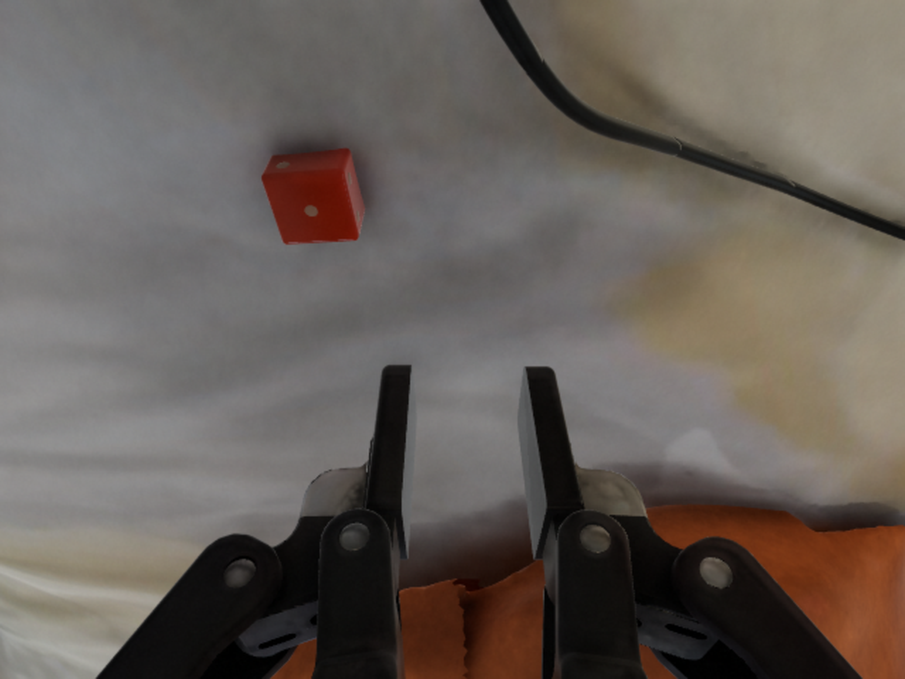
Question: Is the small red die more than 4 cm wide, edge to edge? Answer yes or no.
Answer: No.

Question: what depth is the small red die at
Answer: Roughly 11 cm.

